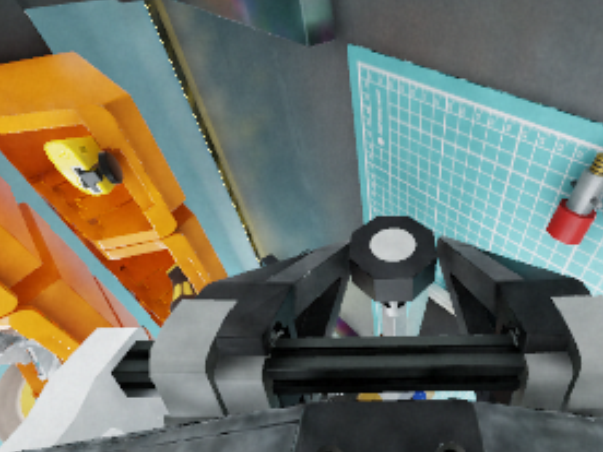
The yellow utility knife at (x=84, y=149) is at a depth of 25 cm.
The black octagonal knob at (x=392, y=274) is at a depth of 13 cm.
Pixel (x=215, y=143) is at a depth of 68 cm.
